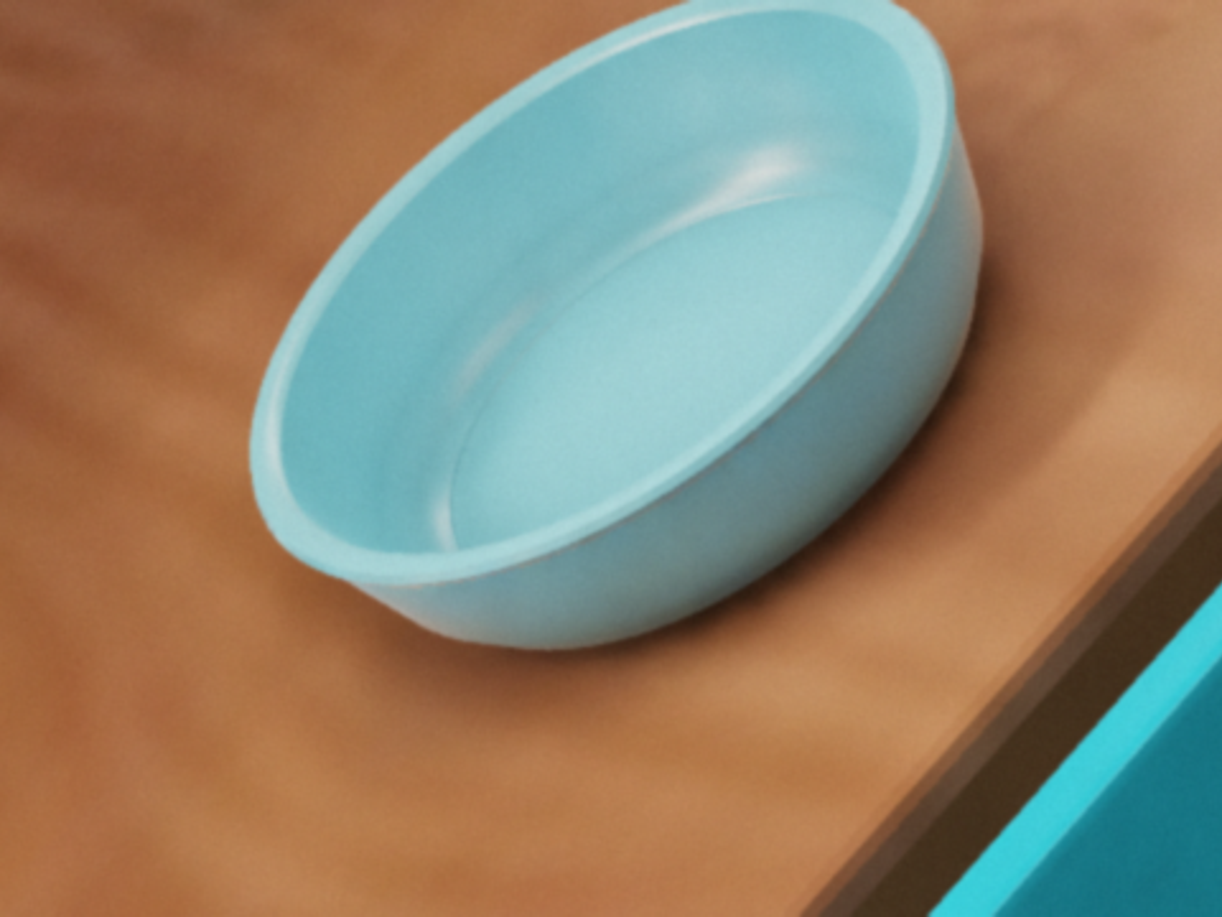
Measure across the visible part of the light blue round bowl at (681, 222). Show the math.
Real span ≈ 6.9 cm
Edges: (320, 570), (954, 94)
Apparent span = √((954 - 320)² + (570 - 94)²) = 793 px
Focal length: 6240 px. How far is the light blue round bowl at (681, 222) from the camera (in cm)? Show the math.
Depth = focal length · real span / apparent span = 6240 · 6.9 / 793 = 54.3 cm
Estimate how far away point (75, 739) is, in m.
0.579
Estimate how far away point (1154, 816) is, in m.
0.472
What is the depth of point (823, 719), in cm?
51.8
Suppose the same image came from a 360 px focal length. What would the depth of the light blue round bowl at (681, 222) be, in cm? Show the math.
Depth = focal length · real span / apparent span = 360 · 6.9 / 793 = 3.1 cm
